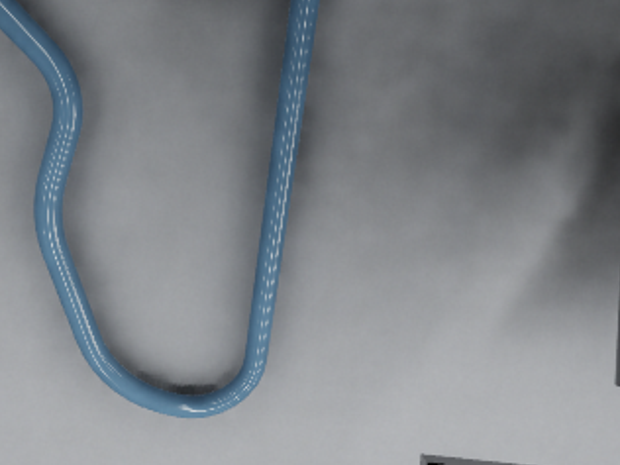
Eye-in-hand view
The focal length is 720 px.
Input: Identify whichever of the spot at column 167, row 51 and the spot at column 518, row 346 lies farther from the camera.
Output: It's the spot at column 518, row 346.
Input: what is distance of the blue hanger seen at column 277, row 203 to the camera
Report lengths in centimetres.
Output: Roughly 12.4 centimeters.
Input: Need to know the nearer one: the spot at column 509, row 365 or the spot at column 4, row 452.
Output: The spot at column 4, row 452 is in front.
Input: Calculate the distance from the blue hanger seen at column 277, row 203 to the spot at column 444, row 350. Report lengths in centimetres.
Output: I'd say 5.6 centimeters.
Input: I want to know how far the spot at column 146, row 440 is from the camera. Report lengths in centimetres.
Output: 14.5 centimeters, roughly.
Input: How far is it from the spot at column 4, row 452 over to the spot at column 146, row 440 in centimetres?
Output: Somewhere around 2.8 centimeters.
